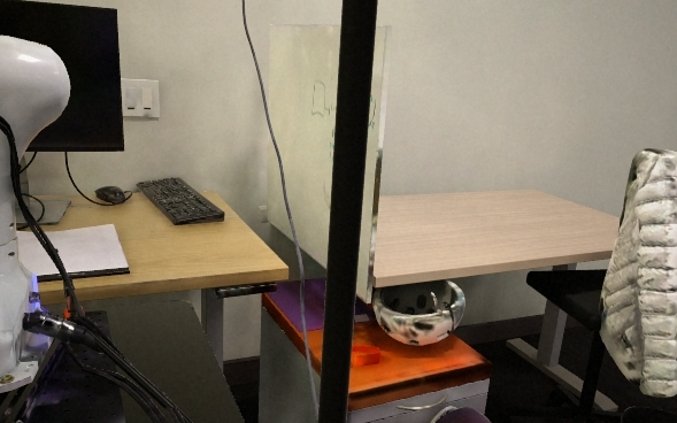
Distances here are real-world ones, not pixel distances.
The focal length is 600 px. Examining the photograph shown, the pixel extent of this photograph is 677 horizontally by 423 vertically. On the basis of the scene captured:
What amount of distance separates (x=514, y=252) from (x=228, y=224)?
79.8 cm

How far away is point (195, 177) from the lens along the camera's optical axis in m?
2.00

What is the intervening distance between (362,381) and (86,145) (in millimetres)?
906

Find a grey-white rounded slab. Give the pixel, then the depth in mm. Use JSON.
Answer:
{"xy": [670, 328], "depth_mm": 1337}

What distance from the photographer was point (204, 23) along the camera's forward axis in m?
1.89

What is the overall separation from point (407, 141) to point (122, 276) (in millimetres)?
1327

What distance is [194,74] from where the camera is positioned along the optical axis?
6.279 feet

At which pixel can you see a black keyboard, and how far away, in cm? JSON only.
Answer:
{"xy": [172, 194], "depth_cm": 175.9}

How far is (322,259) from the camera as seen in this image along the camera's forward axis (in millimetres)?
1621

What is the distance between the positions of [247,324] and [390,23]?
120.4cm

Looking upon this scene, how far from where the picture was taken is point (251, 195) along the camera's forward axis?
6.855 ft

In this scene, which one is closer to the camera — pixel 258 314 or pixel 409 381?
pixel 409 381

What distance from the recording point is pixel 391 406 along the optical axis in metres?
1.29

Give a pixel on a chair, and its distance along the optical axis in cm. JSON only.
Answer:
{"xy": [579, 299], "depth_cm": 173.9}

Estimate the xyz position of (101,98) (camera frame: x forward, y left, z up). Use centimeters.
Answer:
(153.3, 59.0, 28.2)

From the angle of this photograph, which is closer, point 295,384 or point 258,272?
point 258,272

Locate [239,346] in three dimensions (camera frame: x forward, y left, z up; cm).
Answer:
(222.6, 36.8, -50.5)

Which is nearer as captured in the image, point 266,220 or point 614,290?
point 614,290

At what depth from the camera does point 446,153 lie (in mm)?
2347

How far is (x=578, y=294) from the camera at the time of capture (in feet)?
5.82
